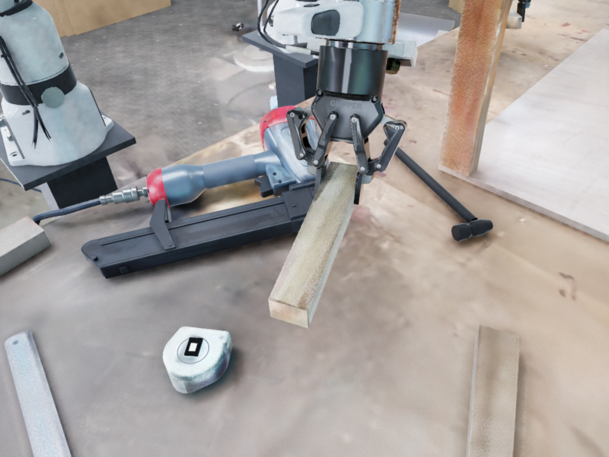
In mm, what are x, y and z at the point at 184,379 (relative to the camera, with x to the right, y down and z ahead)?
(-122, 154, 522)

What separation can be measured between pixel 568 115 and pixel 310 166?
54.6 centimetres

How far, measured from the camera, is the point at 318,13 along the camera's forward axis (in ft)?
1.62

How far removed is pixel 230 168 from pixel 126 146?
10.19 inches

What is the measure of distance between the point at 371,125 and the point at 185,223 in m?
0.29

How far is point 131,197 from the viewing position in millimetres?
752

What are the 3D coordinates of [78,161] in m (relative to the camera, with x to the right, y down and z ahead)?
(-0.383, -0.113, 0.866)

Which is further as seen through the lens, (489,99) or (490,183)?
(490,183)

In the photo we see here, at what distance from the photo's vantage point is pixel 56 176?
2.799 feet

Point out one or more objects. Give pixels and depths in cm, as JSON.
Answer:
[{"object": "metal ruler", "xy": [38, 416], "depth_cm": 52.7}, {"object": "wooden block", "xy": [310, 265], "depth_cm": 51.3}, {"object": "black hammer", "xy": [462, 232], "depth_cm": 67.4}, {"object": "thin wooden strip", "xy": [500, 372], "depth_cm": 51.1}, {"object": "white tape measure", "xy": [204, 366], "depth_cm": 53.1}, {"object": "grey block", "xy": [14, 240], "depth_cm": 69.7}]

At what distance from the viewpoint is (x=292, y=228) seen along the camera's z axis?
2.289ft

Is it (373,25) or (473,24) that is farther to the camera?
(473,24)

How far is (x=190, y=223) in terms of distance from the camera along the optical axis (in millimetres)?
697

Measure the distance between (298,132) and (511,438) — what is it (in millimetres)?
382

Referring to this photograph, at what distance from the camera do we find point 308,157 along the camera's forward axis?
60.9 cm

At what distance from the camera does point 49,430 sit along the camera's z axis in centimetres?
51.5

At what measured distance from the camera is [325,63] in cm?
54.7

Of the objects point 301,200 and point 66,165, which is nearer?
point 301,200
